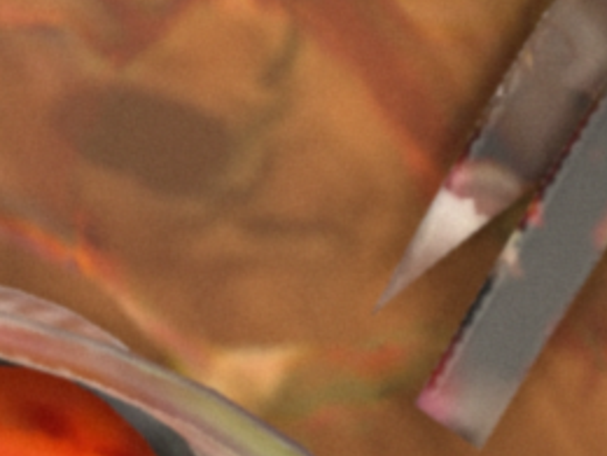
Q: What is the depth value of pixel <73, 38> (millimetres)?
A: 225 millimetres
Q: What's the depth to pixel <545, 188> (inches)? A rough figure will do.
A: 9 inches
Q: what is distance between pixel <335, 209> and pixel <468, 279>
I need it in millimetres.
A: 19 millimetres
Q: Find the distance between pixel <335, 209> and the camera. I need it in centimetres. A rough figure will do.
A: 23 centimetres
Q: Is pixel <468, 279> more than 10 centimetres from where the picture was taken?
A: yep
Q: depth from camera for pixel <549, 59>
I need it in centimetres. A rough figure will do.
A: 23 centimetres
